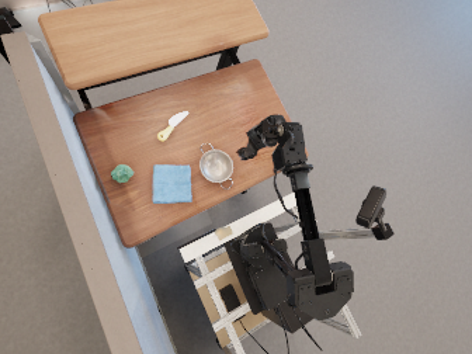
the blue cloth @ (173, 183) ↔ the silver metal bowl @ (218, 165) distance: 14cm
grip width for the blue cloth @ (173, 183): 10cm
